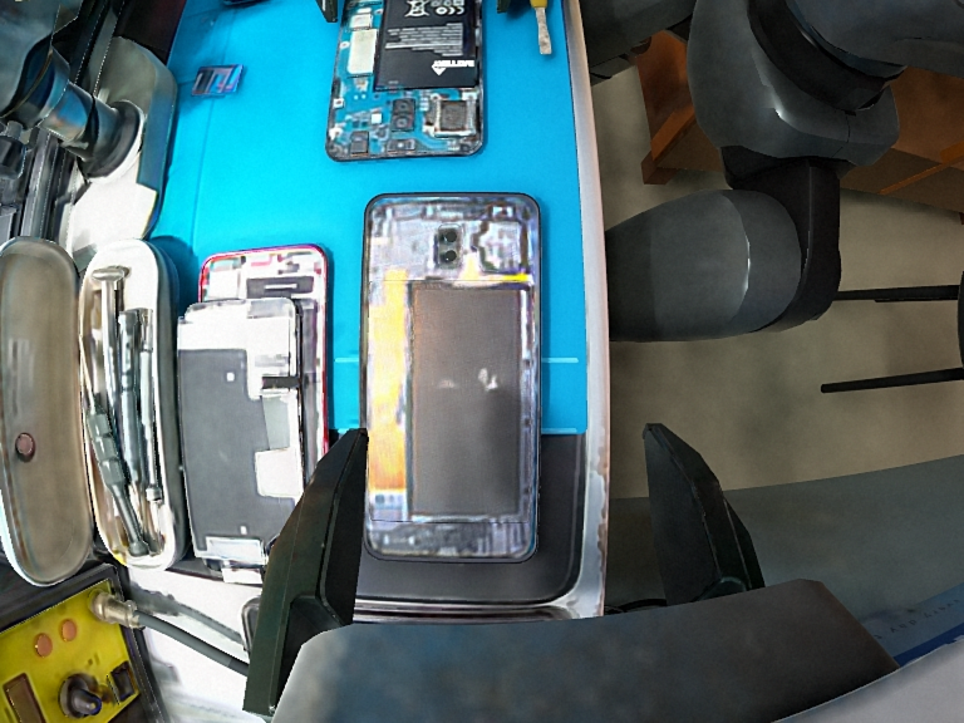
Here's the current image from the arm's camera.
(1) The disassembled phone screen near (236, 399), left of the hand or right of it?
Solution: Confirmed: left.
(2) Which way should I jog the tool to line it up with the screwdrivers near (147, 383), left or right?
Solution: Should be left.
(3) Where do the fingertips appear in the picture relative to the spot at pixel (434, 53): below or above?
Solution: The fingertips appear below the spot at pixel (434, 53) in the picture.
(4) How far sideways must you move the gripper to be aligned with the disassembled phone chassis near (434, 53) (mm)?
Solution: About 31mm to the left.
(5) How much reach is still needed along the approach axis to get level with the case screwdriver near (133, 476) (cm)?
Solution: About 1.7cm along the axis.
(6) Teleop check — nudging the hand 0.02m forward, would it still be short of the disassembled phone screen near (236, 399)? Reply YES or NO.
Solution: YES
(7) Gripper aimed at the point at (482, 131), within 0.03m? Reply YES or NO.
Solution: NO
